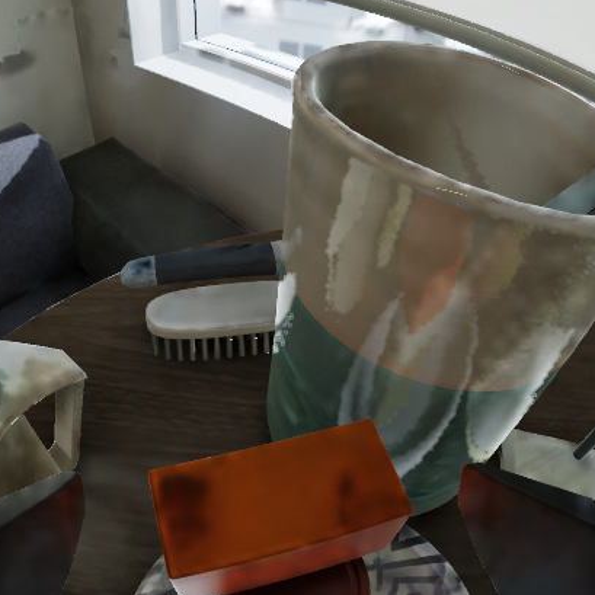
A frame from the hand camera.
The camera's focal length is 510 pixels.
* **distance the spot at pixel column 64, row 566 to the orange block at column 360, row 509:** 7 centimetres
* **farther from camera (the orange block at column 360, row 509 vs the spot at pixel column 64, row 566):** The orange block at column 360, row 509
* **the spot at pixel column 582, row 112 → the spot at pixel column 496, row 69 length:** 4 centimetres
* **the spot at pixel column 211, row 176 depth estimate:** 122 centimetres
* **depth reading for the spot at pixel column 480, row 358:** 14 centimetres
